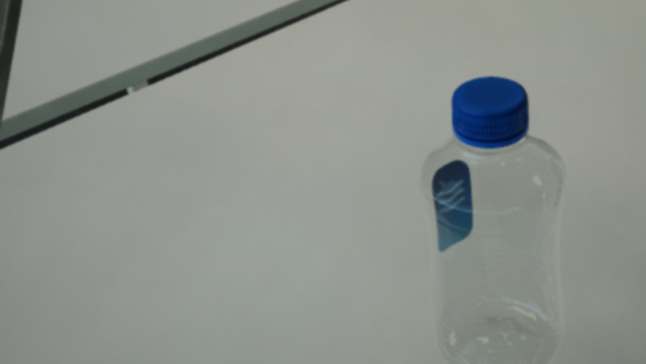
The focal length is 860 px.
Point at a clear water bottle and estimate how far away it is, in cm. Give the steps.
Position in the image: (505, 304)
Edge pixels: (430, 259), (559, 255)
Size in pixels = sqrt((559 - 430)^2 + (259 - 255)^2) = 129 px
Real size ≈ 5.7 cm
Depth = focal length * real size / size in pixels = 860 * 5.7 / 129 = 38.0 cm
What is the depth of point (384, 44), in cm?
72.3
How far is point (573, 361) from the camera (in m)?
0.42
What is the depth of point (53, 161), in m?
0.62
